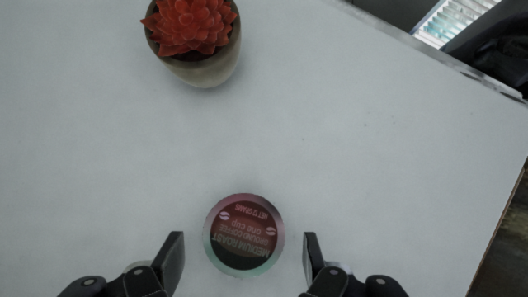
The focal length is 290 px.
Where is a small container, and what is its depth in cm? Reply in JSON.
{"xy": [194, 49], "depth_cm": 17.9}
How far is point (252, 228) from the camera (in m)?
0.174
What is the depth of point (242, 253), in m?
0.172
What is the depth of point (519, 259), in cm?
26.9
